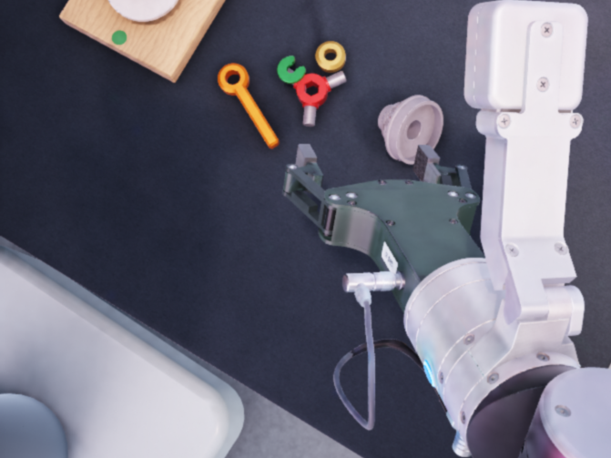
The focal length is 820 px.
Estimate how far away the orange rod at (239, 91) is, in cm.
69.3
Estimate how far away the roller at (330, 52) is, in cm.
68.8
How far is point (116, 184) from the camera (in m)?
0.693
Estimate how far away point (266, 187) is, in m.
0.690
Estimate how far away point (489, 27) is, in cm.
31.3
